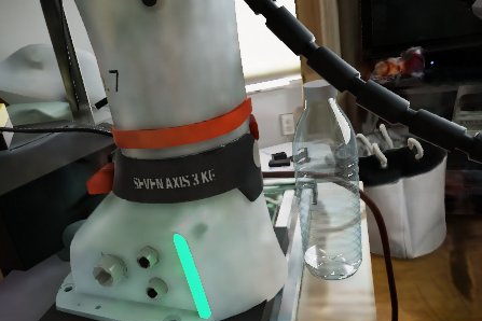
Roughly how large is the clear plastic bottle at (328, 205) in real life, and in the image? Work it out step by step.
Physical size ≈ 18.1 cm
Opposite edges: (321, 100), (334, 279)
Apparent size = √((334 − 321)² + (279 − 100)²) = 179 px
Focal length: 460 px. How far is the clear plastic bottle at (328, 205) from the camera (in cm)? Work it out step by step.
Depth = focal length × physical size ÷ apparent size = 460 × 18.1 ÷ 179 = 46.5 cm
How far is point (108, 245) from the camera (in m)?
0.389
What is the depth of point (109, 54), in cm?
31.6
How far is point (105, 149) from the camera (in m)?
0.557
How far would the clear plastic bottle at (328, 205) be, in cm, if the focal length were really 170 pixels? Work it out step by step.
Depth = focal length × physical size ÷ apparent size = 170 × 18.1 ÷ 179 = 17.2 cm
